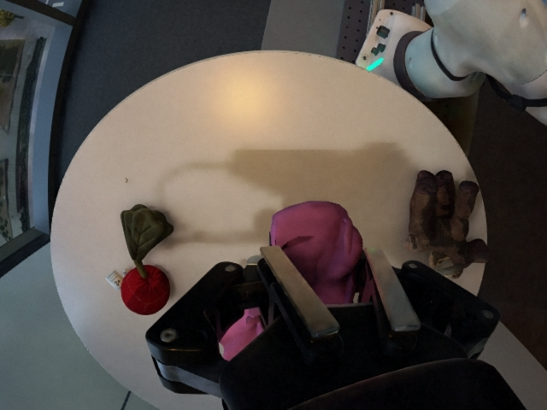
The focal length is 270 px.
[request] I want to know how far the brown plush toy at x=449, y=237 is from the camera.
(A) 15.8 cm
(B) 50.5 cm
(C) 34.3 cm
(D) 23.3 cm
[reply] (C)
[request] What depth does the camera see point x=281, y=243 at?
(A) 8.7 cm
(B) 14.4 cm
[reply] (B)
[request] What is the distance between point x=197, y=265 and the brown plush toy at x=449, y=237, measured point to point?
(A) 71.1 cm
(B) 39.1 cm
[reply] (B)
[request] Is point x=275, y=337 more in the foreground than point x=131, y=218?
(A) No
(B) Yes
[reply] (B)
